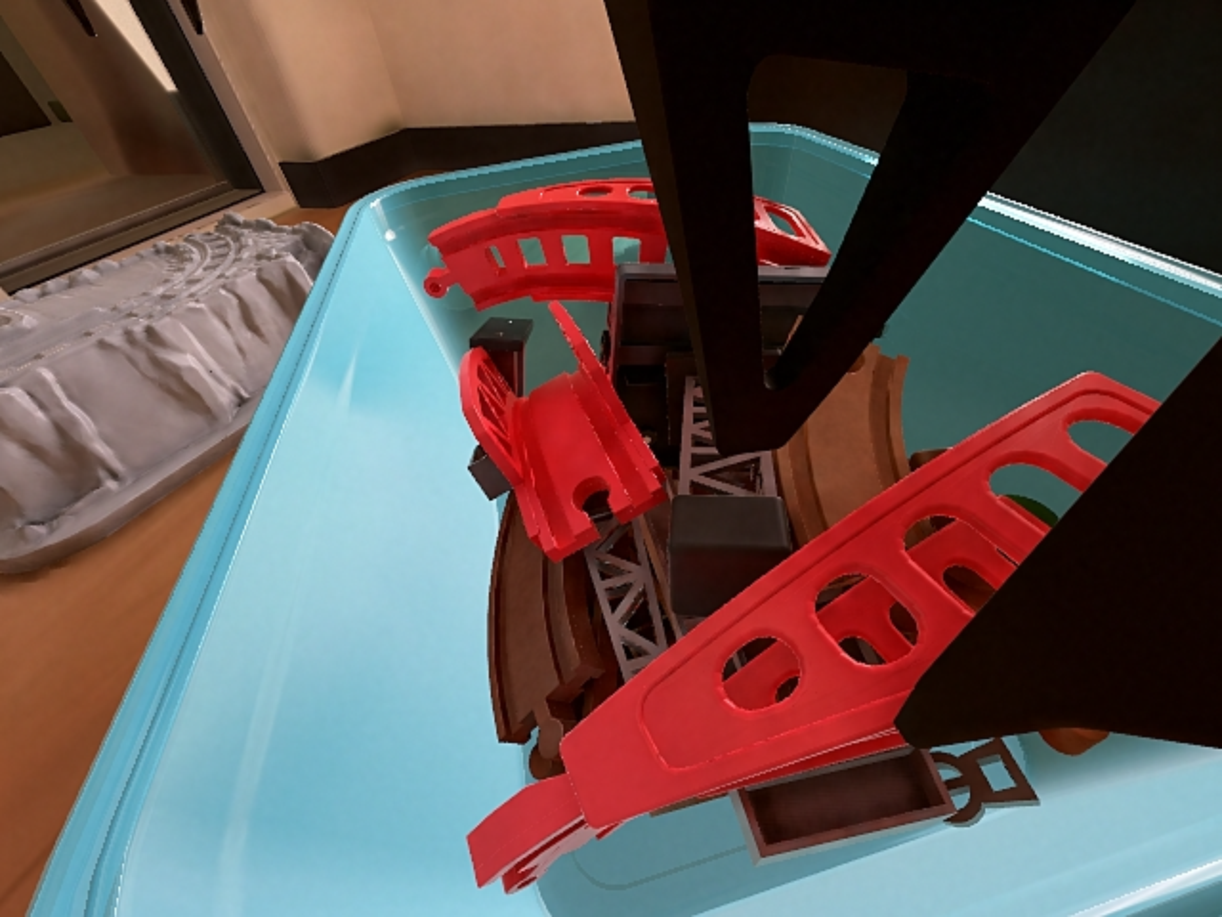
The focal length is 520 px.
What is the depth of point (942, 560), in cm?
12.7
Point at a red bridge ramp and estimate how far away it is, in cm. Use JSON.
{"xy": [650, 719], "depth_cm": 9.7}
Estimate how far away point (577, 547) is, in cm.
15.7
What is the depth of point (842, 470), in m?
0.156
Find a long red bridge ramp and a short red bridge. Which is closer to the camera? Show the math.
Long red bridge ramp: at (468, 232), depth ≈ 23.4 cm
Short red bridge: at (554, 426), depth ≈ 19.0 cm
Depths: 19.0 < 23.4
Answer: short red bridge
